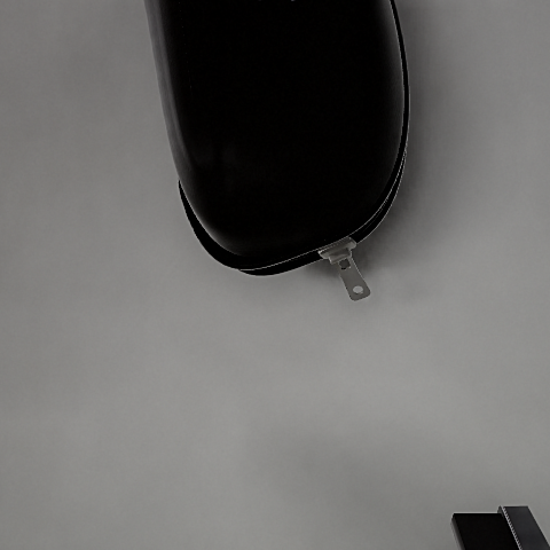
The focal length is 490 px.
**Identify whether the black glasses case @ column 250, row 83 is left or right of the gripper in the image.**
right

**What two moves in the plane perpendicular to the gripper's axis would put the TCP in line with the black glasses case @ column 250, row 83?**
right by 1.2 cm and up by 6.2 cm

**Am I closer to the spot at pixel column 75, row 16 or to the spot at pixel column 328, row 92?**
the spot at pixel column 328, row 92

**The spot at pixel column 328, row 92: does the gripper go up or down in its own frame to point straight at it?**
up

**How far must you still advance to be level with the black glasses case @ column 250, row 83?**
5.6 cm

